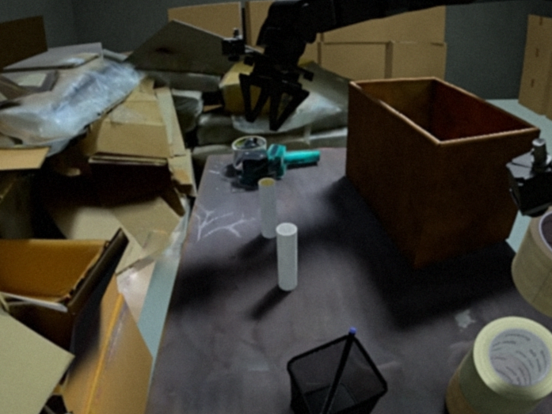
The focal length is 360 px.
What's the depth to the tape roll near [482, 387]? Answer: 0.285 m
Please identify which of pixel [509, 388] and the brown box near [396, 165] is nearest the camera. Answer: pixel [509, 388]
Can you tell me which is farther away, pixel [100, 344] or pixel [508, 117]? Answer: pixel [100, 344]
Which object, pixel [385, 137] or pixel [451, 209], has more distance to the camera? Answer: pixel [385, 137]
